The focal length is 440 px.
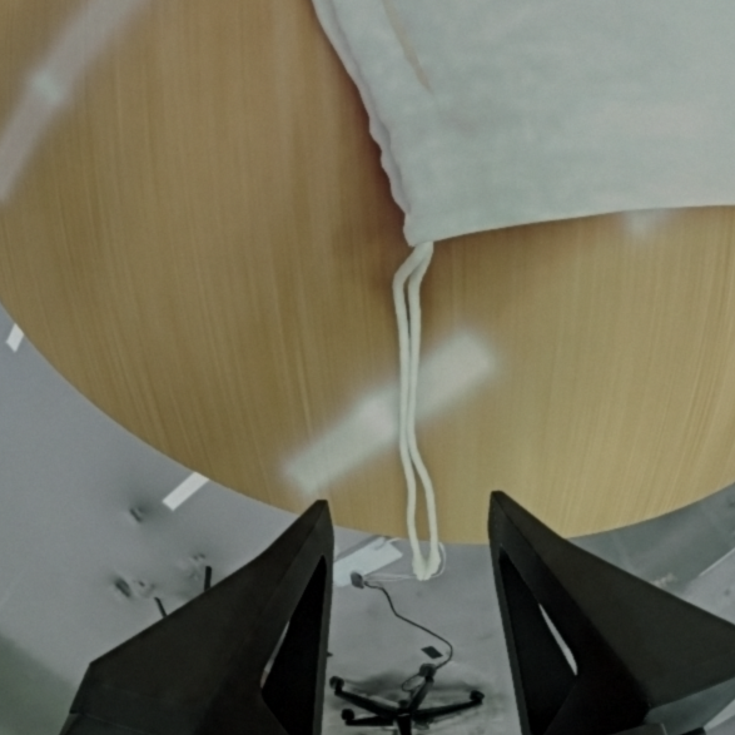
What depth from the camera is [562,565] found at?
6.3 cm

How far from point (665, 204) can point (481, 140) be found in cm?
6.8

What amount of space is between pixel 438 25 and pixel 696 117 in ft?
0.297

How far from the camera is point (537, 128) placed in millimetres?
109

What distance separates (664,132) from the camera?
106 mm

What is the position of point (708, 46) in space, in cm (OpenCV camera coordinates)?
(11.2, -11.1, 8.9)

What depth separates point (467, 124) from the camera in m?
0.111

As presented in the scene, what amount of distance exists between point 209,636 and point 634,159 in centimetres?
16.0

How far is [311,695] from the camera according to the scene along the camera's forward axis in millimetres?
77

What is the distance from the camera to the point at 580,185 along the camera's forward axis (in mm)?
115

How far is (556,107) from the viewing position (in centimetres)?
10.6

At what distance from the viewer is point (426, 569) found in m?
0.196

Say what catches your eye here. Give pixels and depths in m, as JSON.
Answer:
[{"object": "white power strip", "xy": [367, 554], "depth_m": 1.174}, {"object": "office chair", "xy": [400, 715], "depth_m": 1.477}]

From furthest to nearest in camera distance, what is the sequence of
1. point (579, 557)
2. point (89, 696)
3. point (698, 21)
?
1. point (698, 21)
2. point (579, 557)
3. point (89, 696)

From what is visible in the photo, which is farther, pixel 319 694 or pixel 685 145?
pixel 685 145

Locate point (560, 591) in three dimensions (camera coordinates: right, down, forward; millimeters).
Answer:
(29, 35, 58)

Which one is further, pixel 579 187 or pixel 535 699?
pixel 579 187

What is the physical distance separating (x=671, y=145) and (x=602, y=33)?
44 mm
